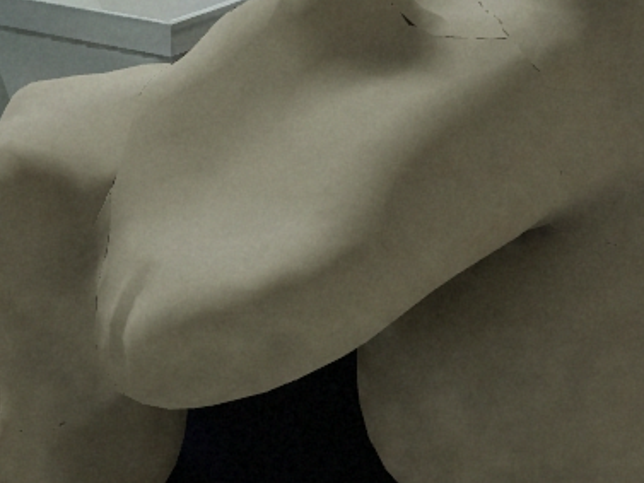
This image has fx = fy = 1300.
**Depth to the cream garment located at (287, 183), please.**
It's roughly 39 cm from the lens.

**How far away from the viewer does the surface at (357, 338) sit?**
About 38 cm.

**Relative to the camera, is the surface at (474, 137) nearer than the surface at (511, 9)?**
yes

